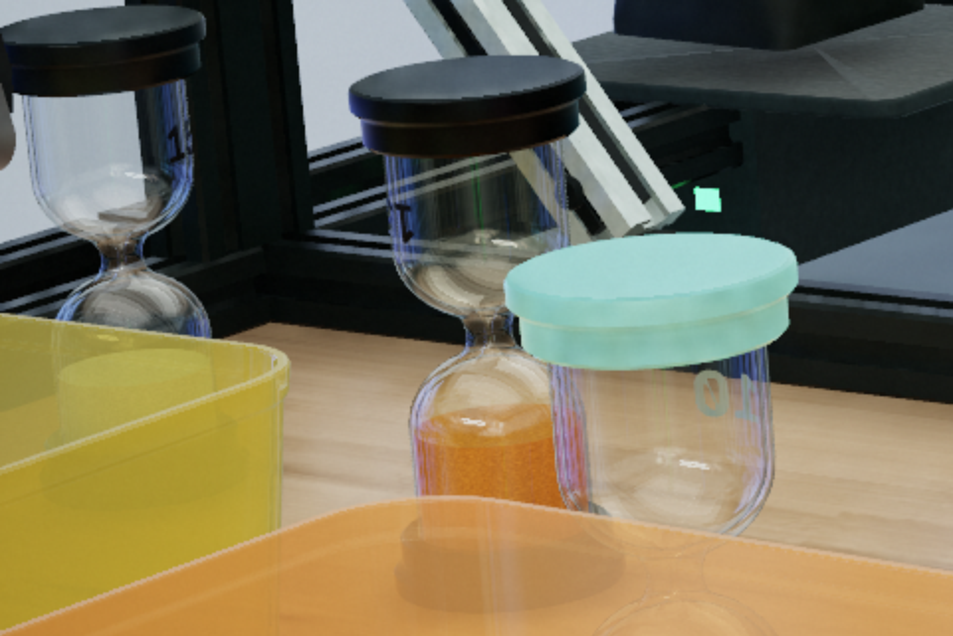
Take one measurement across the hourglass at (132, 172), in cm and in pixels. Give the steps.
True size ≈ 3.5 cm
Endpoints: (29, 174), (193, 171)
Apparent size = √((193 − 29)² + (174 − 171)²) = 164 px
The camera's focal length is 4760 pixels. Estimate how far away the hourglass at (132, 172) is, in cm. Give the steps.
Depth = focal length × true size ÷ apparent size = 4760 × 3.5 ÷ 164 = 101.6 cm
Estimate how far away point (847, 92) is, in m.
1.281
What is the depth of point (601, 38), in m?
1.392
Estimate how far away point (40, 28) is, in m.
1.013
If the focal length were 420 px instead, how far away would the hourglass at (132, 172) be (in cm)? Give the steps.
Depth = focal length × true size ÷ apparent size = 420 × 3.5 ÷ 164 = 9.0 cm
